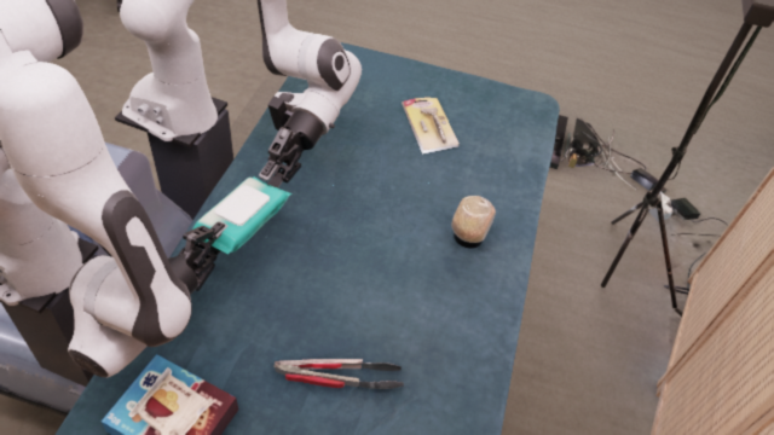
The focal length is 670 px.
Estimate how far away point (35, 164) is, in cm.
77.9
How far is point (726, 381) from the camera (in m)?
1.551
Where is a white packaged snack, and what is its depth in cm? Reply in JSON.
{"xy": [178, 417], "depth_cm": 106.5}
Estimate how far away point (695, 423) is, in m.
1.630
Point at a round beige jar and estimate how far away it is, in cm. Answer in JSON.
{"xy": [469, 212], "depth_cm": 137.1}
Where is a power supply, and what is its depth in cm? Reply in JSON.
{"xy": [688, 212], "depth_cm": 257.7}
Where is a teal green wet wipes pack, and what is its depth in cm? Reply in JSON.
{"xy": [250, 210], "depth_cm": 126.8}
